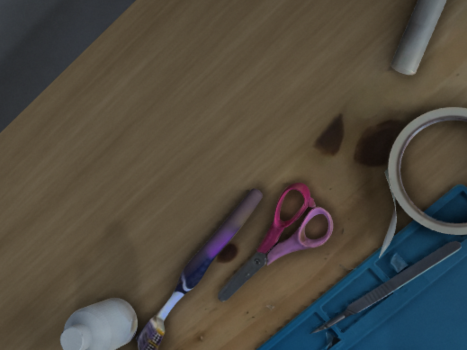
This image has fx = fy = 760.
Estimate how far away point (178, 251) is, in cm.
69.6
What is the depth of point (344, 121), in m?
0.654
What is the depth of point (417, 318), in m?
0.614
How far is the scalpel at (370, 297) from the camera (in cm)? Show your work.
Actual span ≈ 13.9 cm
Opposite edges: (315, 332), (459, 242)
Apparent span = sqrt((459 - 315)^2 + (332 - 242)^2) = 170 px
Distance = focal length * actual span / apparent span = 760 * 13.9 / 170 = 62.1 cm
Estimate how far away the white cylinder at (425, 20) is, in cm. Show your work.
Actual span ≈ 2.1 cm
Opposite edges: (411, 14), (435, 25)
Apparent span = sqrt((435 - 411)^2 + (25 - 14)^2) = 26 px
Distance = focal length * actual span / apparent span = 760 * 2.1 / 26 = 61.4 cm
